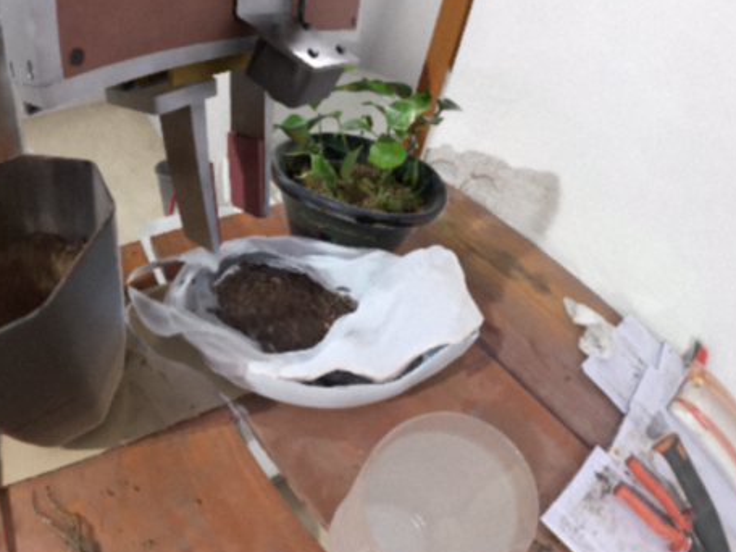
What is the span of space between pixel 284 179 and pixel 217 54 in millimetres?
228

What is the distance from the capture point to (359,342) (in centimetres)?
20.9

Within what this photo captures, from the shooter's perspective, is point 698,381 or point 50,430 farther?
point 698,381

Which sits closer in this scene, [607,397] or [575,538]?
[575,538]

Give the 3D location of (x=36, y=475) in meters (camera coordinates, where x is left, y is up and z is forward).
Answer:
(0.229, -0.145, 0.145)

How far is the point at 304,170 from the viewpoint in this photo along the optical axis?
0.408 metres

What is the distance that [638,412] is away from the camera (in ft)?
1.038

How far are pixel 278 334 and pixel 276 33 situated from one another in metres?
0.234

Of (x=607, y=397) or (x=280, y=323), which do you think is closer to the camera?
(x=280, y=323)

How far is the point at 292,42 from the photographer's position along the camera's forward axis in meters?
0.089

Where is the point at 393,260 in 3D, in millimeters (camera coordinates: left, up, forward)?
(-22, 13, 314)

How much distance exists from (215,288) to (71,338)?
182 mm

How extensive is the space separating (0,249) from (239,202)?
0.221 meters

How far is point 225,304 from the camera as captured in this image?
0.940 feet

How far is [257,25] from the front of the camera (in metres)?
0.086

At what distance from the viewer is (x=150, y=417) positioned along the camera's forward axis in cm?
21.7

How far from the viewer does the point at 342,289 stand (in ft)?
1.140

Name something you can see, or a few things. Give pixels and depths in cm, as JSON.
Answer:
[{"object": "potted plant", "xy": [404, 199], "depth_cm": 41.9}, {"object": "dark octagonal pot", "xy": [42, 252], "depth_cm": 19.1}]
